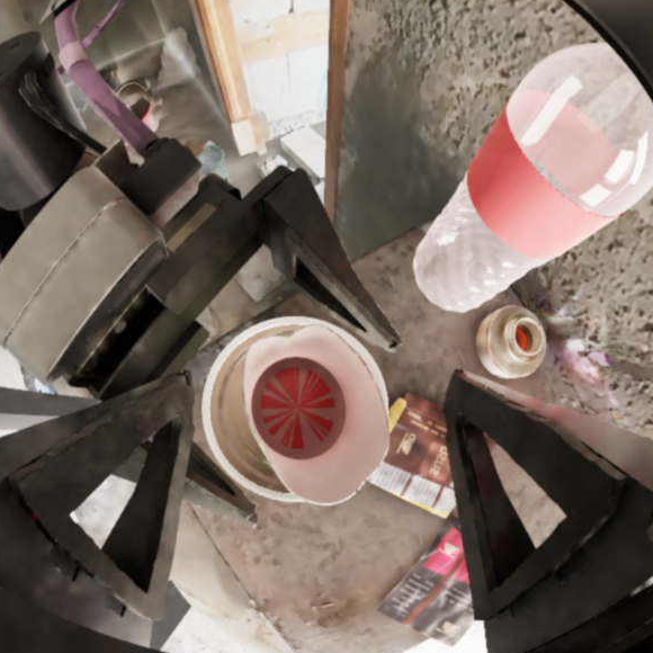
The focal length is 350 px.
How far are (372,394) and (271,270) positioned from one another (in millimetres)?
1357

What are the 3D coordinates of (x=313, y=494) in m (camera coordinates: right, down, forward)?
(-0.004, 0.048, 0.093)

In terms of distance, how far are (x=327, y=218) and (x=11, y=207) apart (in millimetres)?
140

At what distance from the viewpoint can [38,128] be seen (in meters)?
0.08

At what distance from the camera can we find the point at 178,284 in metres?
0.11

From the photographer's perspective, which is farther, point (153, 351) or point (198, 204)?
point (153, 351)

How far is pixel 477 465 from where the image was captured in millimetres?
79

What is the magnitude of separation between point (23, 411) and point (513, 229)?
0.72 m

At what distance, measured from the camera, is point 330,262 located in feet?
0.43

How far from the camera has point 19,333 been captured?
4.9 cm

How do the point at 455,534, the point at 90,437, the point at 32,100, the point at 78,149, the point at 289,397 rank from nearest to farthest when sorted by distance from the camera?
the point at 90,437 → the point at 32,100 → the point at 78,149 → the point at 289,397 → the point at 455,534

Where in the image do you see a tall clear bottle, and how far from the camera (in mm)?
[604, 145], 72 mm

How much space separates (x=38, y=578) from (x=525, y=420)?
0.09 m

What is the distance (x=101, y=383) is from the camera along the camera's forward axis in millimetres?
130

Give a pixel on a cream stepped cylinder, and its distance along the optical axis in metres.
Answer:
(502, 321), 0.233 metres

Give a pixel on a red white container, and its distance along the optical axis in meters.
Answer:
(338,419), 0.172 meters

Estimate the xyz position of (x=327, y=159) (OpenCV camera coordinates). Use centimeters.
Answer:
(0.2, -33.8, 65.4)

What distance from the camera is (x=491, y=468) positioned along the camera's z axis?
79mm

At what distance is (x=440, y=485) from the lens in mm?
222

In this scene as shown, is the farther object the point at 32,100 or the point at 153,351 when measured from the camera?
the point at 153,351
